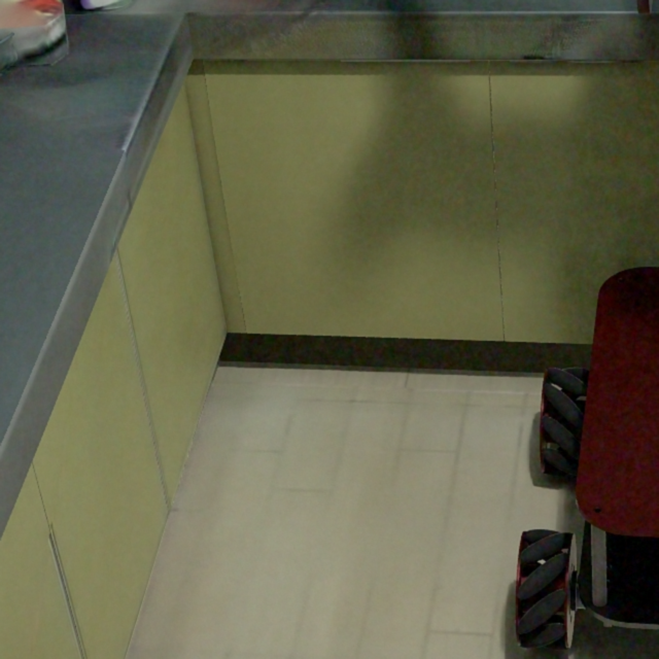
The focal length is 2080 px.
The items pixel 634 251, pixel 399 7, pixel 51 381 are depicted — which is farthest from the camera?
pixel 634 251

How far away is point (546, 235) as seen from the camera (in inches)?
131.57

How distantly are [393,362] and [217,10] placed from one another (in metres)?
0.798

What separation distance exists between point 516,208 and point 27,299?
0.990 m

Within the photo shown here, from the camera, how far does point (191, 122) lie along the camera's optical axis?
10.878 ft

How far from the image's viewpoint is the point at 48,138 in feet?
9.547

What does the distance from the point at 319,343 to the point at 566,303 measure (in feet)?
1.571

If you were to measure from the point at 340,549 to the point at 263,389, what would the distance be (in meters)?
0.436

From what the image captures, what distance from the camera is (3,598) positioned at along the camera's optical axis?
8.152 ft

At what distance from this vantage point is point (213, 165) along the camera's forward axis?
11.035 ft

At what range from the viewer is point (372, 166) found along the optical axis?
3.311 meters

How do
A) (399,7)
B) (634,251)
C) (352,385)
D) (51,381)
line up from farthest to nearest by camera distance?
(352,385) → (634,251) → (399,7) → (51,381)

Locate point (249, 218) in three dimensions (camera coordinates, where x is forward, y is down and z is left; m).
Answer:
(3.419, -0.182, 0.131)

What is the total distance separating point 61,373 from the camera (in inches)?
102.12

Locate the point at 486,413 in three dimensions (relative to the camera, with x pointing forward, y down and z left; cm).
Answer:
(354.7, 14.3, -26.8)

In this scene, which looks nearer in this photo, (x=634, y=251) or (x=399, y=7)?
(x=399, y=7)

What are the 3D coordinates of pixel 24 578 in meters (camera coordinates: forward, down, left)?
(2.556, 0.306, 0.376)

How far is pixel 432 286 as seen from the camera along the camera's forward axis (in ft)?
11.312

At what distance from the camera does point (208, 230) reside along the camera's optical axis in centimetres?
344.8

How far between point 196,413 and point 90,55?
2.115 feet

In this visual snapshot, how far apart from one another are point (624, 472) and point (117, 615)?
2.448 feet

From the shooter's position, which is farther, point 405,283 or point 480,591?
point 405,283

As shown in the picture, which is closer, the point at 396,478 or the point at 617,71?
the point at 617,71
